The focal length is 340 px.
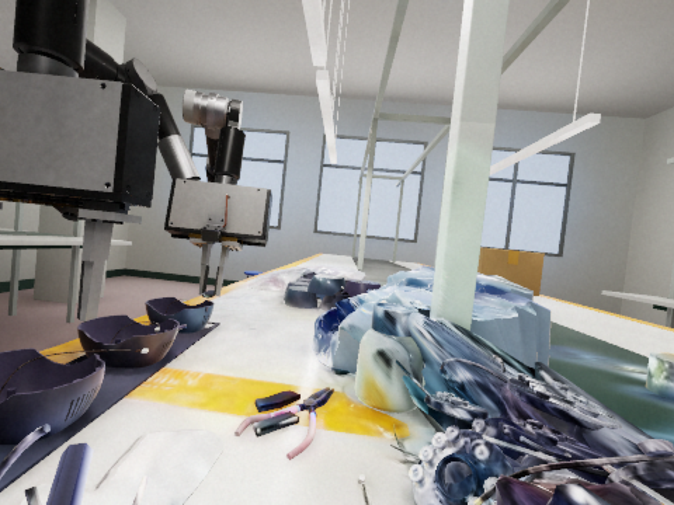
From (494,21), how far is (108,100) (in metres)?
0.359

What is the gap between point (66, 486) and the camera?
0.098ft

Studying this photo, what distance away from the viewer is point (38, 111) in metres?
0.223

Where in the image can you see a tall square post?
(465,146)

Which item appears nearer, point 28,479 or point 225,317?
point 28,479

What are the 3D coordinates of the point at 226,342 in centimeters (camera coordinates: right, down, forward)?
(-16.7, 13.6, 49.6)

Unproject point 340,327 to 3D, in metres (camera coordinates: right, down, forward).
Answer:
(0.003, 0.097, 0.433)

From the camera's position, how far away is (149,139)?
257 mm

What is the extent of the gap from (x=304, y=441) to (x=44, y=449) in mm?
182

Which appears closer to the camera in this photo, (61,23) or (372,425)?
(61,23)

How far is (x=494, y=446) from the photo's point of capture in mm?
211

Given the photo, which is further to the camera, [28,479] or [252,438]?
[252,438]

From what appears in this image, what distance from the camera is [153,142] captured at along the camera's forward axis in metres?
0.263

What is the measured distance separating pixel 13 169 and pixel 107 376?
220 mm

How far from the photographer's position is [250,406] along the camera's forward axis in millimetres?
321

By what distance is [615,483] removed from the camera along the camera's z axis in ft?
0.544

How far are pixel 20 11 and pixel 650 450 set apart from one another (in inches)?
17.44

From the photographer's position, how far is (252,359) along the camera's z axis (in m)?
0.441
